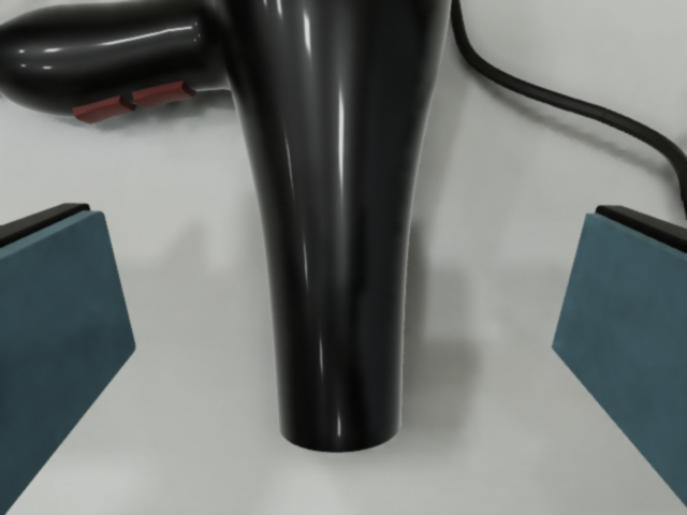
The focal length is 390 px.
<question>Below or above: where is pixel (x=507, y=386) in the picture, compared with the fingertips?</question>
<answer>Below.</answer>
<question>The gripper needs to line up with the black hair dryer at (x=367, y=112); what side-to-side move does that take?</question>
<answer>0.7cm right.</answer>
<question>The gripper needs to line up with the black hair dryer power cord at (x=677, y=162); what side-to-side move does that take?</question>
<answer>13.9cm right.</answer>
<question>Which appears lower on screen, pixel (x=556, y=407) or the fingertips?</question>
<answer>Pixel (x=556, y=407).</answer>
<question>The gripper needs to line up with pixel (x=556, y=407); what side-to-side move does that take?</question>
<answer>9.1cm right.</answer>
